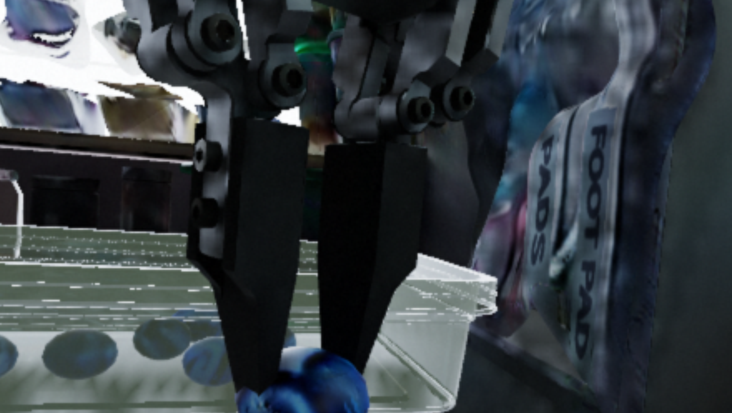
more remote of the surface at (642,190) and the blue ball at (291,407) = The surface at (642,190)
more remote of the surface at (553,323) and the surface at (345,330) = The surface at (553,323)
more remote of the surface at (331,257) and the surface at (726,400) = The surface at (726,400)
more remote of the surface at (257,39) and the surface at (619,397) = The surface at (619,397)
